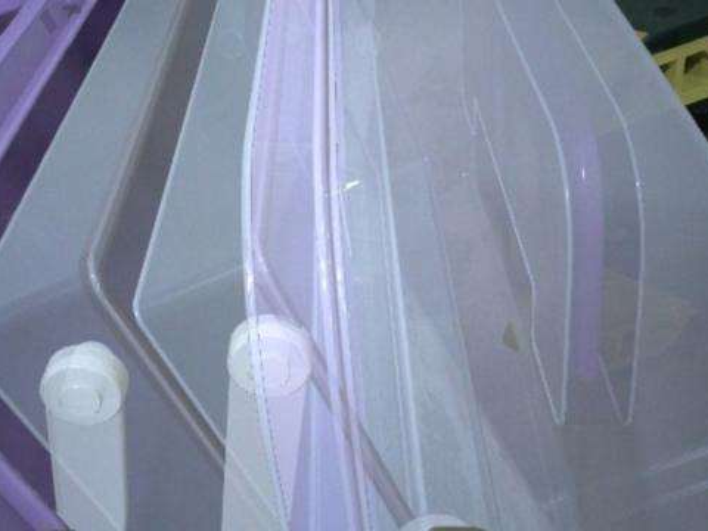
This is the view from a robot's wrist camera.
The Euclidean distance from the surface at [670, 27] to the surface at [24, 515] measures 200 millimetres.
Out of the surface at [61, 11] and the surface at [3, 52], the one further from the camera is the surface at [61, 11].
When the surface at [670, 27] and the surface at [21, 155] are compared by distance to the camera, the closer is the surface at [670, 27].
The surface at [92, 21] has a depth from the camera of 332 millimetres.
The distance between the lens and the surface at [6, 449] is 222 millimetres.
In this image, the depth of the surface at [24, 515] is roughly 109 millimetres.
